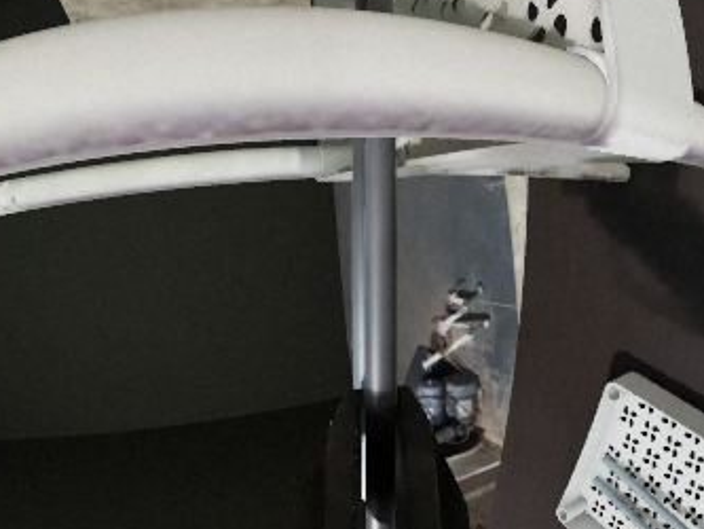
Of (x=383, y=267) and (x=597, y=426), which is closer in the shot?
(x=383, y=267)

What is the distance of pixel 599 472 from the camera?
0.322 meters

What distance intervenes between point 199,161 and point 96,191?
0.053 m

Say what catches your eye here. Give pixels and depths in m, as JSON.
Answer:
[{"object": "grey rod", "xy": [387, 278], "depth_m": 0.111}, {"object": "white shelf rack", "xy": [98, 108], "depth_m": 0.034}]

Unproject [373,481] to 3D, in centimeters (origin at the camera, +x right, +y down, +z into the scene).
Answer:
(0.5, 6.2, 10.8)

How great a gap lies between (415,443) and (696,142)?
0.099 metres

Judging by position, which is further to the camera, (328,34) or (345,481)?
(345,481)

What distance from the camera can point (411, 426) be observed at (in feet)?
0.330

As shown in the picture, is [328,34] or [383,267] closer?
[328,34]

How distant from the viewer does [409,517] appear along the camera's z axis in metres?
0.079

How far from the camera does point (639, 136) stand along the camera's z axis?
0.059 m

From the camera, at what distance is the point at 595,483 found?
316mm

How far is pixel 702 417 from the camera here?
0.217m

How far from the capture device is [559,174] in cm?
26.1

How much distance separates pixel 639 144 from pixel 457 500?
3.47 inches

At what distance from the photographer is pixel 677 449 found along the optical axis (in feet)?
0.790

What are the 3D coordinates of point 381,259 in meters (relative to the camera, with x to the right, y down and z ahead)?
(0.008, -0.001, 0.111)
